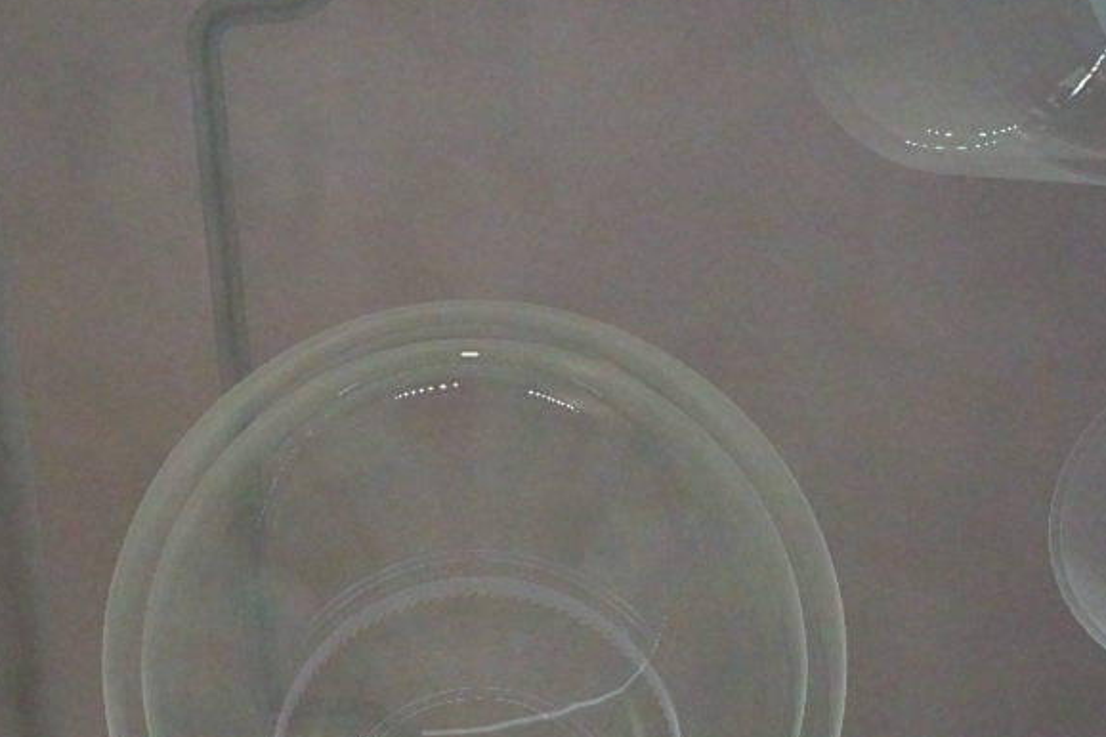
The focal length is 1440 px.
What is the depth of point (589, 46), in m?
0.176
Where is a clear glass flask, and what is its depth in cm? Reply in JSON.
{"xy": [478, 631], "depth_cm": 12.0}
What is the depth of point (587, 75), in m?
0.177
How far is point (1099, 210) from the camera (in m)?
0.180
